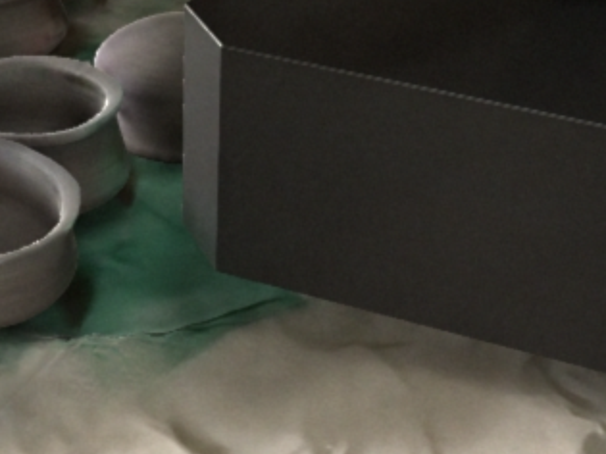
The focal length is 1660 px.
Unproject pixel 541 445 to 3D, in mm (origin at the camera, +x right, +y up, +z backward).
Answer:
(185, -169, -1295)

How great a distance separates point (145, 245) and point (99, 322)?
12.3cm

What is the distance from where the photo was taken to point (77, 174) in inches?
59.66

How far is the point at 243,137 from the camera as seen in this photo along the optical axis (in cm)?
132.9

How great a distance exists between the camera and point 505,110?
122.9 centimetres

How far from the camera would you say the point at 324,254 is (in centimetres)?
135.1

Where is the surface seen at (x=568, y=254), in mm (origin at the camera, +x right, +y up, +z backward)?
(200, -21, -1265)

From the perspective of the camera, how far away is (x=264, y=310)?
144.4 centimetres

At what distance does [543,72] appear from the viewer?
4.192 ft

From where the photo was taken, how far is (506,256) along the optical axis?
1.286m

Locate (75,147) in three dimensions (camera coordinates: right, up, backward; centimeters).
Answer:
(-20.7, 7.3, -151.1)

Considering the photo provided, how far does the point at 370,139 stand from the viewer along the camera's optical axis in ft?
4.215

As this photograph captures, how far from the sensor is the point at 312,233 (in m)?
1.346
